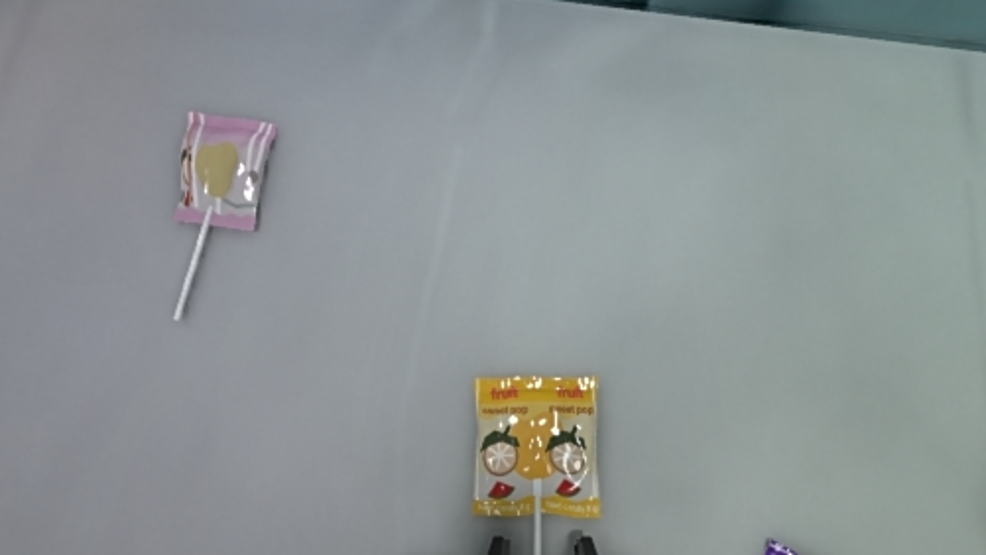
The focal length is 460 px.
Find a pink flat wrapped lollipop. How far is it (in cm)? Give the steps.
Location: (225, 174)
Opposite edges: (175, 213), (253, 227)
Apparent span = sqrt((253 - 175)^2 + (227 - 213)^2) = 79 px
Physical span: about 4.1 cm
Distance = focal length * physical span / apparent span = 460 * 4.1 / 79 = 23.9 cm
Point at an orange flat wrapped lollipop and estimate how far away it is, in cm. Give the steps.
Location: (536, 430)
Opposite edges: (472, 510), (600, 508)
Apparent span = sqrt((600 - 472)^2 + (510 - 508)^2) = 128 px
Physical span: about 5.7 cm
Distance = focal length * physical span / apparent span = 460 * 5.7 / 128 = 20.5 cm
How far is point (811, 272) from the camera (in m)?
0.232
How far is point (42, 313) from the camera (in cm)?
22.7
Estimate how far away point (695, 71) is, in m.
0.256
